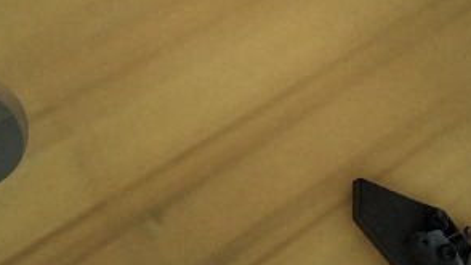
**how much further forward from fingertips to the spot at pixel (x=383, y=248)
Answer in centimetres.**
About 14.3 cm.

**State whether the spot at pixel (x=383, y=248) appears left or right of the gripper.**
Right.

